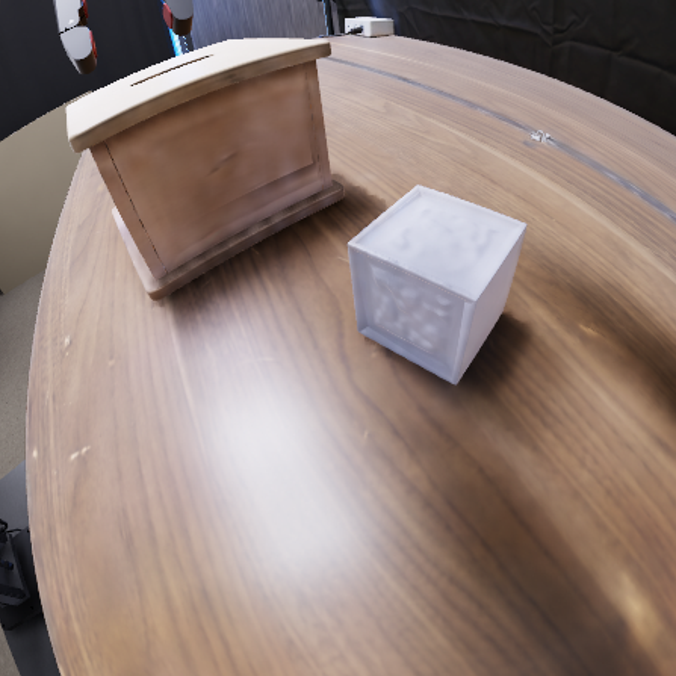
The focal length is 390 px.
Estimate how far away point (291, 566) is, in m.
0.12
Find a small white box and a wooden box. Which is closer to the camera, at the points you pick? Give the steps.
Small white box: at (424, 285), depth ~ 13.5 cm
Wooden box: at (229, 185), depth ~ 20.6 cm
Comparison: 13.5 < 20.6
Answer: small white box
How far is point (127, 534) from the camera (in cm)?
12.4
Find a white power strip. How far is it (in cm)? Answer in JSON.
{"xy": [363, 31], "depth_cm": 77.1}
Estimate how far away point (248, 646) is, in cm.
9.8
